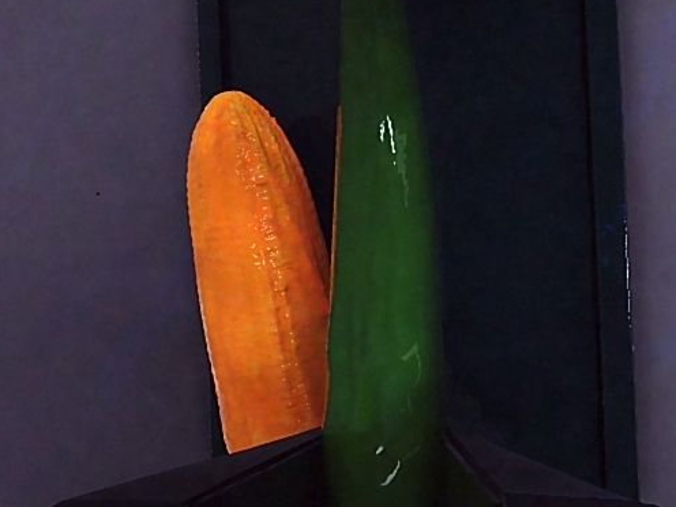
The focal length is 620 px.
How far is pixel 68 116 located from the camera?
0.296 metres

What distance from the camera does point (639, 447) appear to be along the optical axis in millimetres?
203

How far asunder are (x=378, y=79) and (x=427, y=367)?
0.236ft

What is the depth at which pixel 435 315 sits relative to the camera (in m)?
0.159

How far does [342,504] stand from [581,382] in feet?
0.328

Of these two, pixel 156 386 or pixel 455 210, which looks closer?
pixel 455 210

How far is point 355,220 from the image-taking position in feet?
0.520

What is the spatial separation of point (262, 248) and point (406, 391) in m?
0.076

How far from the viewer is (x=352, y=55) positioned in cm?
15.1

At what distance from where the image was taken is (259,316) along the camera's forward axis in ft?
0.670

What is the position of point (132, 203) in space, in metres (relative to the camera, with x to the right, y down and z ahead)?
(-0.086, -0.023, 0.285)

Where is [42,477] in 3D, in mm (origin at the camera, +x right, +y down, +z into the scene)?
(-128, 99, 315)

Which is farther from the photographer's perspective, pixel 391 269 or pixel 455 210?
pixel 455 210

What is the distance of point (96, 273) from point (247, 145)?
12.4 centimetres

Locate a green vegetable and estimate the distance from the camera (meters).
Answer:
(380,401), 0.148 meters

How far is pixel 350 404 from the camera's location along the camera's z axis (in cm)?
15.1

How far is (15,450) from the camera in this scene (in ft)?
1.052

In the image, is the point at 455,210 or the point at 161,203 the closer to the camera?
the point at 455,210
